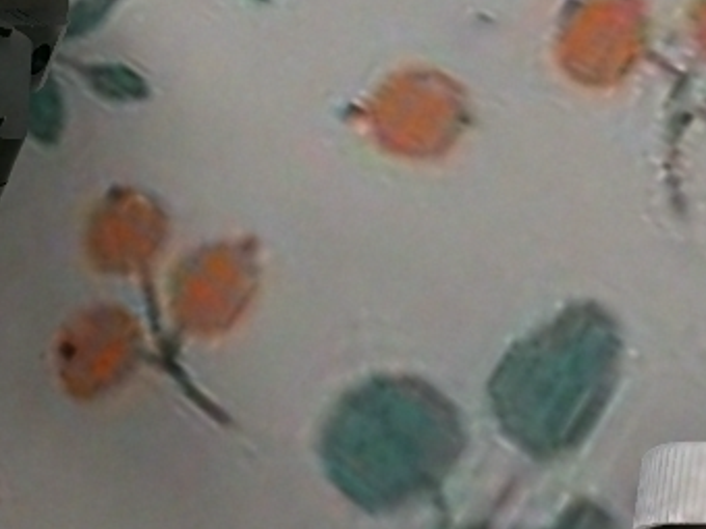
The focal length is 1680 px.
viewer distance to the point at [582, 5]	40.4 cm
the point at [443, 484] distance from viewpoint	37.5 cm
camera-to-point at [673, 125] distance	39.0 cm
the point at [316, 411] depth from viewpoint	38.6 cm
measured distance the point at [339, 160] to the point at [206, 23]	5.1 cm
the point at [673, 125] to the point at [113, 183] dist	13.4 cm
